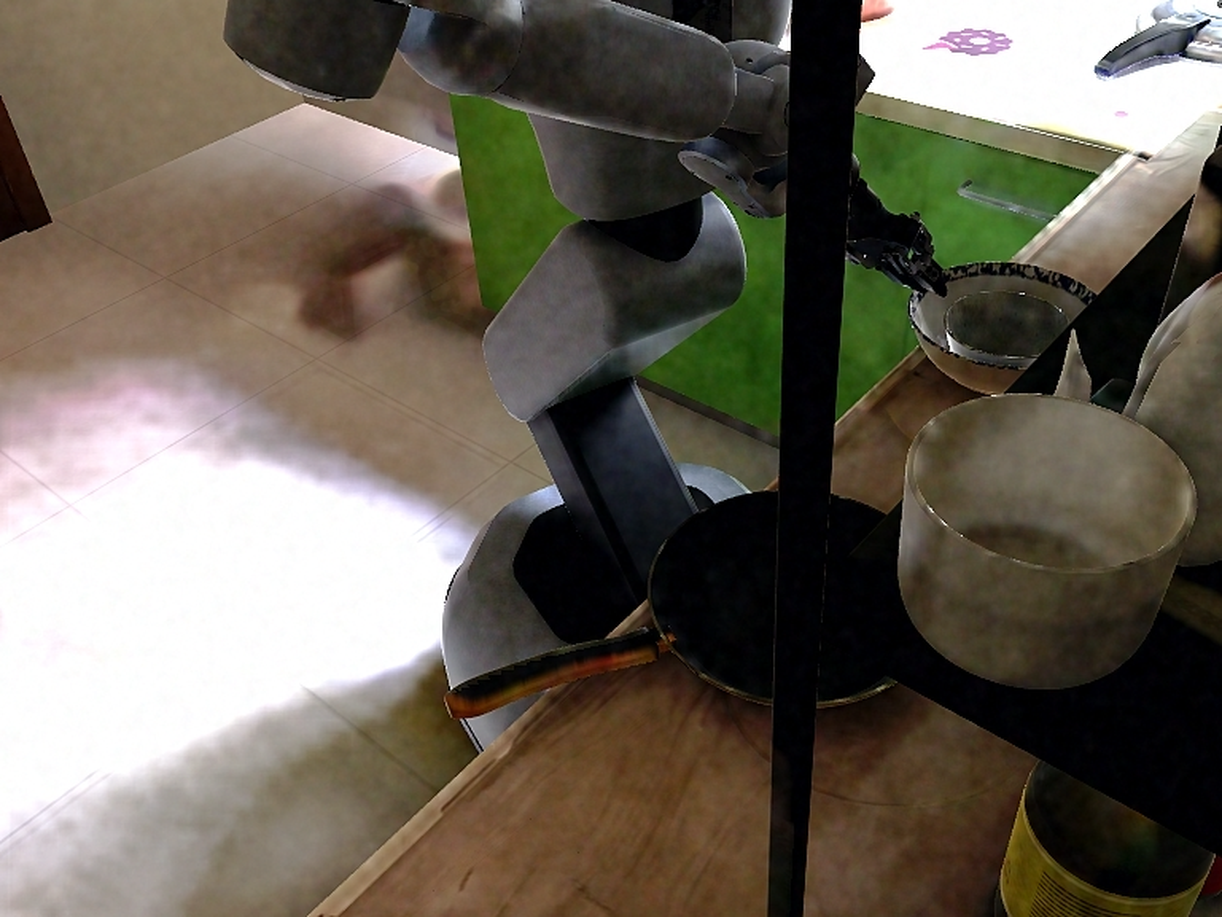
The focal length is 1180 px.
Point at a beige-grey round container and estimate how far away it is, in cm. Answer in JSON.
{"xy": [1014, 500], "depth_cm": 51.9}
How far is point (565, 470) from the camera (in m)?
1.552
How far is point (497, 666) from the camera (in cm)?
154.8
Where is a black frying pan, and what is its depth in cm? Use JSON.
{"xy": [718, 602], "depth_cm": 91.2}
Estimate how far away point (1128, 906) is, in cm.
59.4
